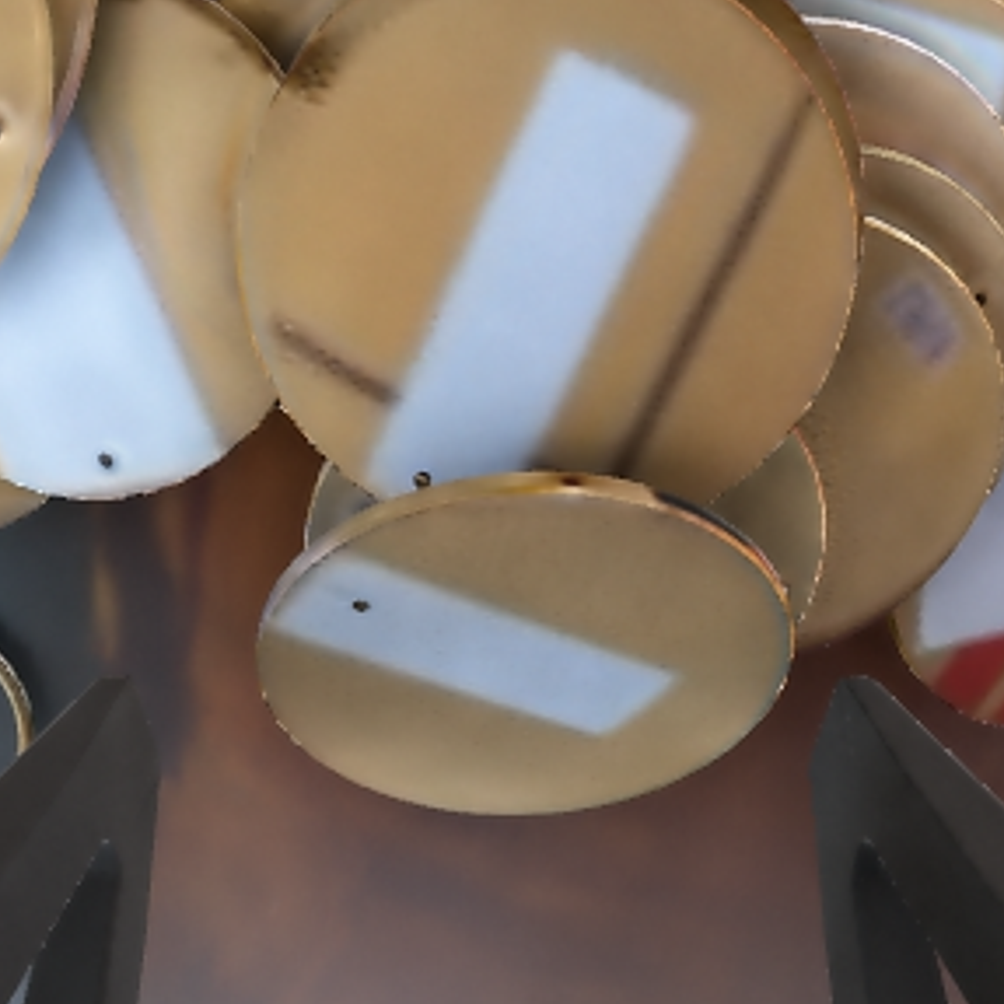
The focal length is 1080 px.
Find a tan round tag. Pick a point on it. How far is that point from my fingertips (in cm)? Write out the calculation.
Where the fingertips would meet: at (485, 725), depth: about 9.8 cm
Tan round tag: at (425, 610), depth: about 9.3 cm
Ahead = object depth - fingertip depth = 9.3 - 9.8 = -0.5 cm
Right of the fingertips: about -0.5 cm
Down from the fingertips: about -1.1 cm
Distance = sqrt(ahead^2 + right^2 + down^2) = sqrt((-0.5)^2 + (-0.5)^2 + (-1.1)^2) = 1.3 cm
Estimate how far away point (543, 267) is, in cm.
8.4
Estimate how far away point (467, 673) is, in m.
0.099
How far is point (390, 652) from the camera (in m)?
0.097
